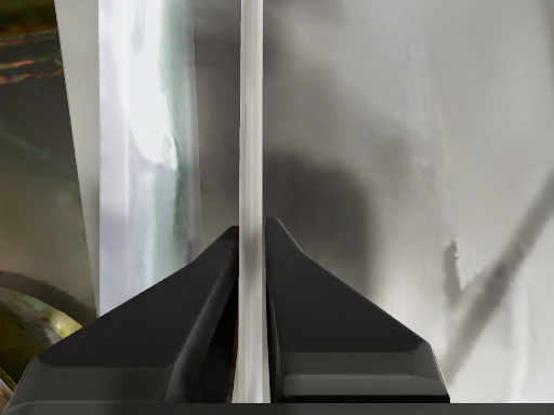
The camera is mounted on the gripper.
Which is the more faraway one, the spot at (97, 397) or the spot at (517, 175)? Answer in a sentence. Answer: That's the spot at (517, 175).
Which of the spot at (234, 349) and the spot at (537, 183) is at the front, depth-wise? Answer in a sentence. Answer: Pretty sure it's the spot at (234, 349).
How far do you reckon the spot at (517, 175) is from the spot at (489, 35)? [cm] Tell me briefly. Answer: Somewhere around 6.0 cm.
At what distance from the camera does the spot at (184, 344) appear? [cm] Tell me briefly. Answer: 6.5 cm.
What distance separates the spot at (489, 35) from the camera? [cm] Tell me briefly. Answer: 19.8 cm, roughly.
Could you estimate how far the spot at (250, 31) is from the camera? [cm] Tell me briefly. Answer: About 12.2 cm from the camera.
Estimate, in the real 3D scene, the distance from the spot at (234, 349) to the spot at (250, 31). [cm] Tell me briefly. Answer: Best guess: 8.0 cm.
